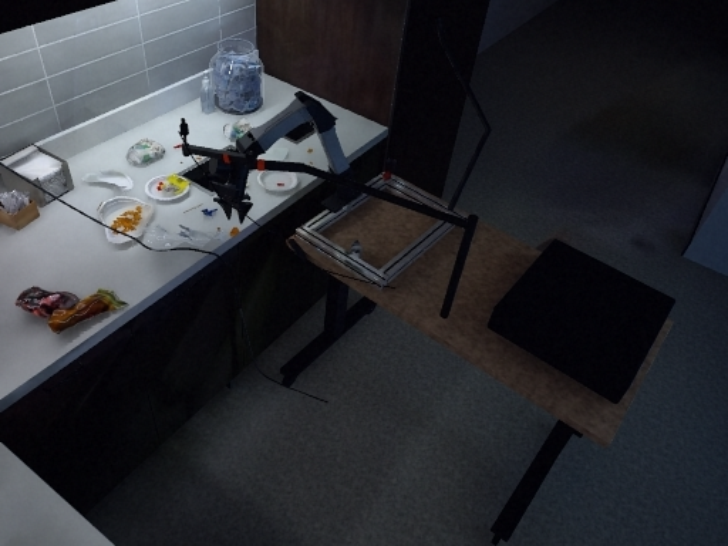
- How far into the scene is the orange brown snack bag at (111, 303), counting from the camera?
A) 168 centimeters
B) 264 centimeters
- A
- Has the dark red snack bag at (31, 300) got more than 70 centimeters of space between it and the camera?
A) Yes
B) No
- A
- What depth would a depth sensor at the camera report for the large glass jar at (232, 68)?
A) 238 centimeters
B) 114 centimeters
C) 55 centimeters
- A
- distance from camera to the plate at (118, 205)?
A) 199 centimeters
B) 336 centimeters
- A
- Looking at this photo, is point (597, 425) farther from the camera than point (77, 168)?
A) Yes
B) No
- B
